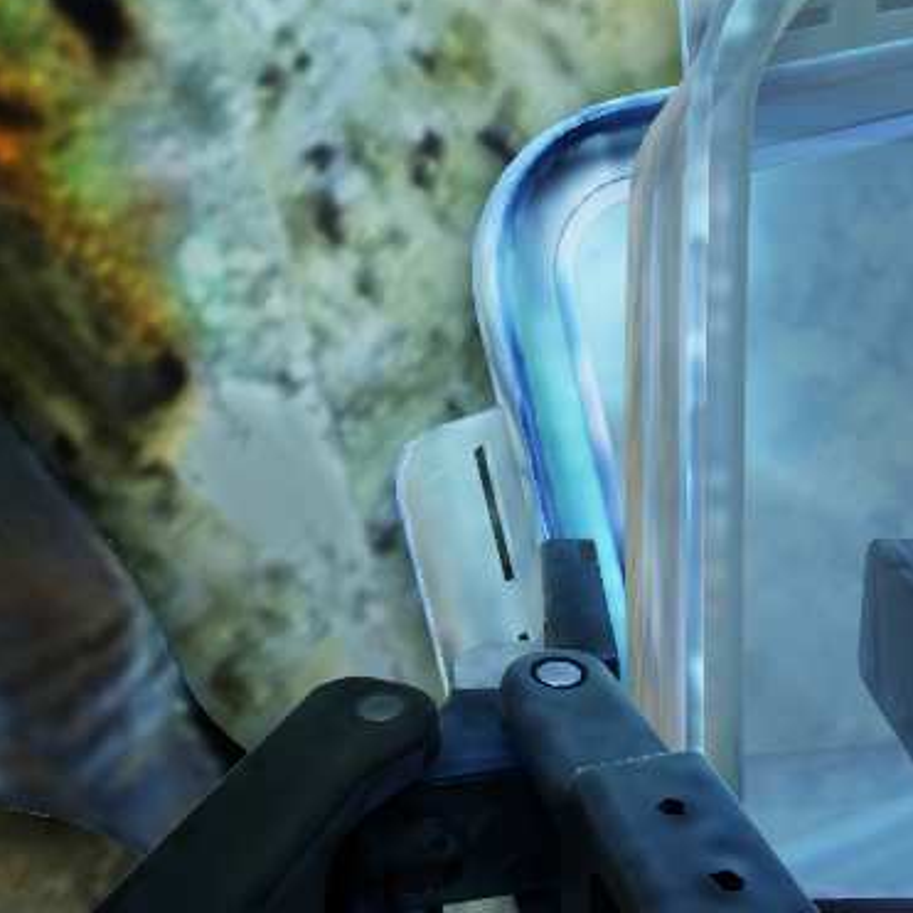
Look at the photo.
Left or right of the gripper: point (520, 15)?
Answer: Left
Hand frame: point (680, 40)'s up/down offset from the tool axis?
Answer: Up 3.0 inches
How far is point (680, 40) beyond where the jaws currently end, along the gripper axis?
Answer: Around 3.3 inches
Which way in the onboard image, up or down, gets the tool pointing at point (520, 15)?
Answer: Up
